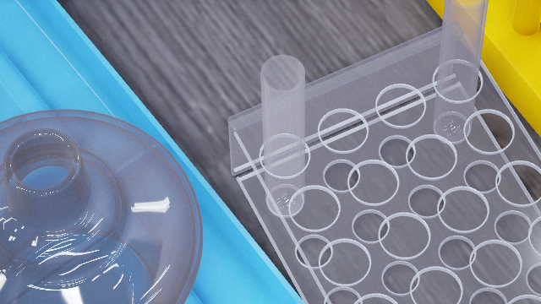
- Quick one: depth of the uncapped clear test tube located at x=286, y=105?
- 58.7 cm, roughly.
- Quick one: depth of the spot at x=338, y=63?
- 67.9 cm, roughly.
- Quick one: depth of the spot at x=175, y=145?
- 64.3 cm, roughly.
- Quick one: depth of the spot at x=103, y=2?
- 69.1 cm, roughly.
- Quick one: depth of the spot at x=239, y=278?
- 64.1 cm, roughly.
- Quick one: depth of the spot at x=234, y=75?
- 67.8 cm, roughly.
- Give me the range from the camera to the spot at x=236, y=269.
- It's roughly 64.2 cm from the lens.
